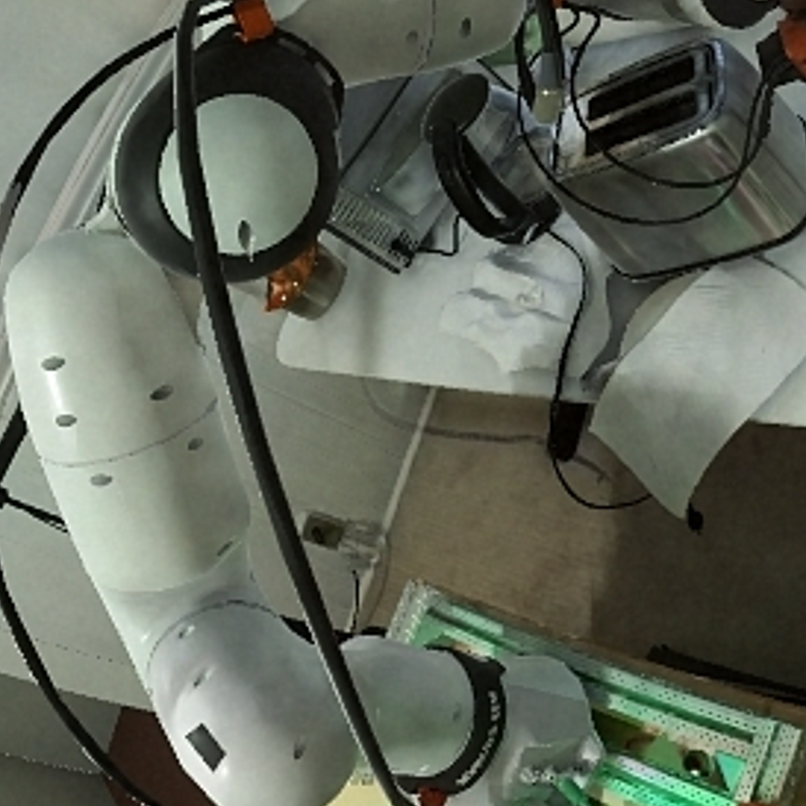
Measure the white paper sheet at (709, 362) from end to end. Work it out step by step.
Real size ~ 26.1 cm
Endpoints: (630, 470), (778, 270)
Size in pixels = sqrt((778 - 630)**2 + (470 - 270)**2) = 249 px
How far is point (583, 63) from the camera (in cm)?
114.5
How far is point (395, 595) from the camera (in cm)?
201.4
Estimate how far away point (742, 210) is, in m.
0.692
